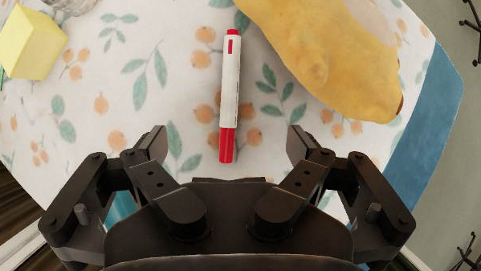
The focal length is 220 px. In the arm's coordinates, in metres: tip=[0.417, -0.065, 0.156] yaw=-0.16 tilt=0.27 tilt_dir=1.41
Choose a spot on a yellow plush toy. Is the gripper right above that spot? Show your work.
Yellow plush toy: pixel (322, 42)
Where the gripper would land: (226, 124)
Gap right in the image ≈ 0.068 m
Gap up in the image ≈ 0.067 m
Image right, in the arm's axes = (cos(yaw), sin(yaw)) = (cos(-0.16), sin(-0.16)) = (0.987, -0.159)
Image up, in the arm's axes = (-sin(yaw), cos(yaw)) = (0.159, 0.987)
Move = gap right * image right + gap up * image up = 0.068 * (0.987, -0.159) + 0.067 * (0.159, 0.987) = (0.078, 0.055) m
Goal = tip + move = (0.417, -0.065) + (0.078, 0.055) = (0.495, -0.010) m
Distance to move = sqrt(0.078^2 + 0.055^2) = 0.095 m
Lined up (within 0.02 m)? 0.095 >= 0.02, so no
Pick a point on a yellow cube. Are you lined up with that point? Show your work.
Yellow cube: pixel (34, 36)
Where the gripper would land: (226, 124)
Gap right in the image ≈ -0.216 m
Gap up in the image ≈ 0.103 m
Image right, in the arm's axes = (cos(yaw), sin(yaw)) = (cos(-0.16), sin(-0.16)) = (0.987, -0.159)
Image up, in the arm's axes = (-sin(yaw), cos(yaw)) = (0.159, 0.987)
Move = gap right * image right + gap up * image up = -0.216 * (0.987, -0.159) + 0.103 * (0.159, 0.987) = (-0.197, 0.136) m
Goal = tip + move = (0.417, -0.065) + (-0.197, 0.136) = (0.220, 0.071) m
Distance to move = sqrt((-0.197)^2 + 0.136^2) = 0.239 m
Lined up (within 0.02 m)? 0.239 >= 0.02, so no
